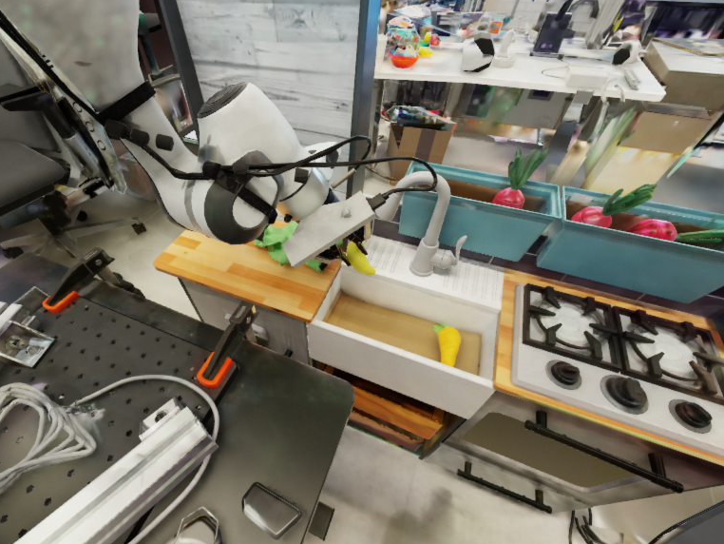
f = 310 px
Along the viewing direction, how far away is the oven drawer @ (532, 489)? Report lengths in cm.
approx. 80.7 cm
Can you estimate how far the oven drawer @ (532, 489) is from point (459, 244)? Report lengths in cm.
approx. 64.8 cm
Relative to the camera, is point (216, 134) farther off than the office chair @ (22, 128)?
no
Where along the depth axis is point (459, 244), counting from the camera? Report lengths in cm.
approx. 62.1 cm
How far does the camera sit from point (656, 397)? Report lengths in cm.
approx. 53.9 cm
